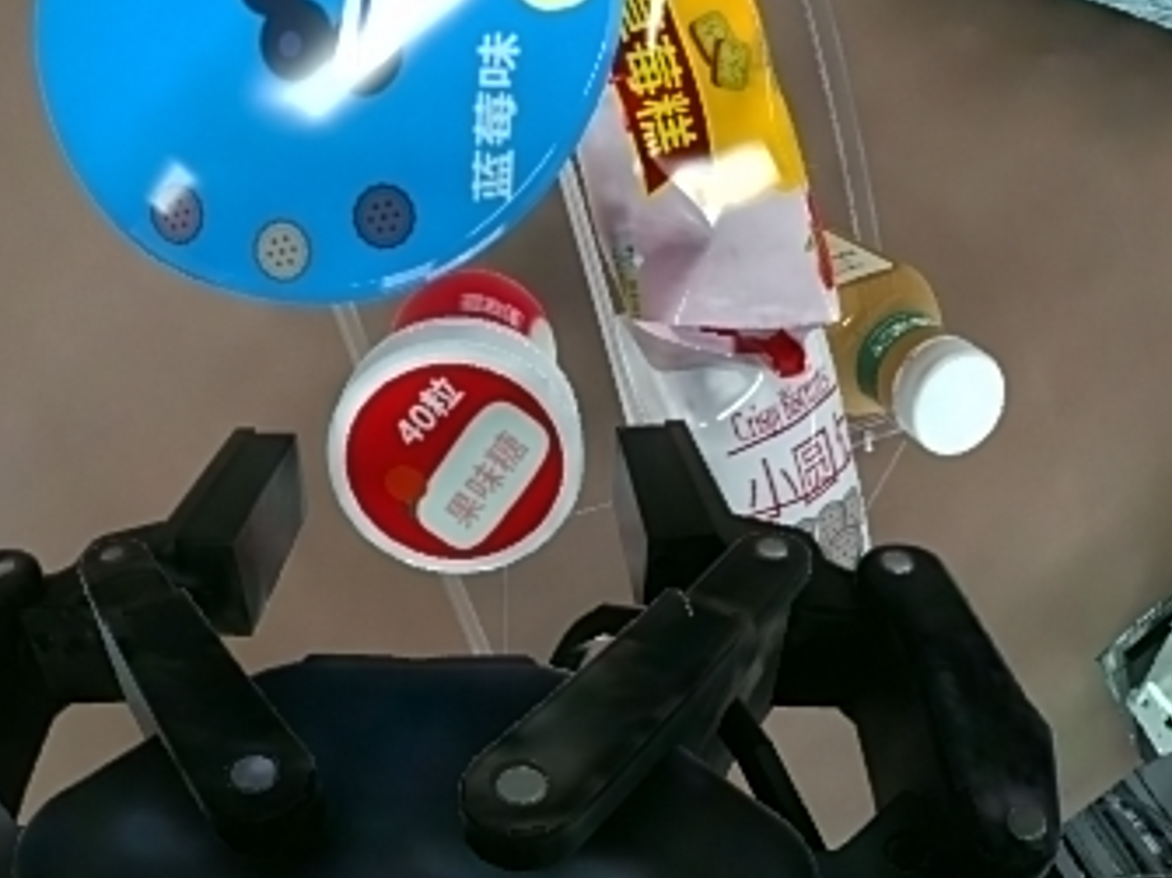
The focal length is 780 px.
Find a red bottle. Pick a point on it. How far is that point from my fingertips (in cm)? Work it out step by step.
Where the fingertips would meet: at (460, 446), depth ≈ 17.6 cm
Red bottle: at (432, 452), depth ≈ 16.0 cm
Ahead = object depth − fingertip depth = 16.0 − 17.6 = -1.6 cm
Right of the fingertips ≈ -0.4 cm
Down from the fingertips ≈ 0.0 cm
Total distance = √(ahead² + right² + down²) = √((-1.6)² + (-0.4)² + 0.0²) = 1.6 cm
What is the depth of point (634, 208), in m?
0.207
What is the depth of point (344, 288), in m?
0.122
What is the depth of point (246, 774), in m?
0.064
